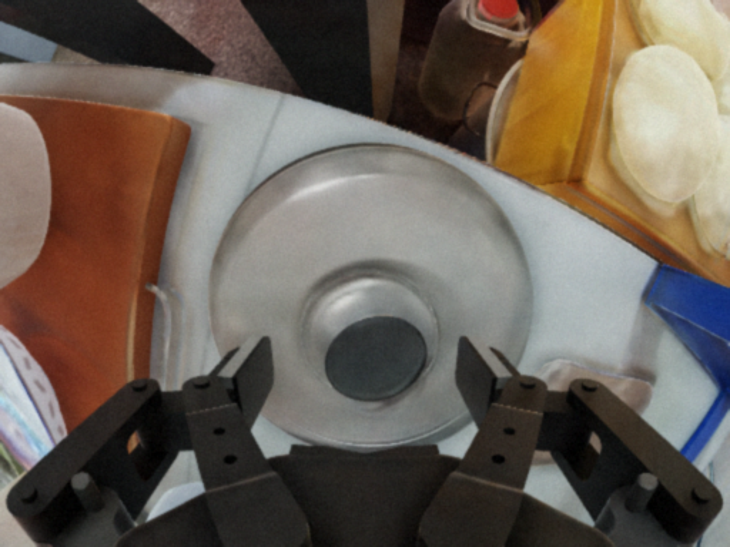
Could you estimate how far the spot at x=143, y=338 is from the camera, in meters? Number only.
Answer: 0.186
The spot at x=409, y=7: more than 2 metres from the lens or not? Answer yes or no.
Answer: no
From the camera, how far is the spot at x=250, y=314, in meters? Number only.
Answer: 0.166
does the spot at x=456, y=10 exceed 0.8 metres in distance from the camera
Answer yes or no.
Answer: no
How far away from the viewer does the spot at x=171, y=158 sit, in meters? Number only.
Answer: 0.162
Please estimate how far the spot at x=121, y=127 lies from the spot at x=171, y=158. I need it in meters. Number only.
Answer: 0.043
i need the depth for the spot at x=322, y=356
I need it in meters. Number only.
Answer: 0.163
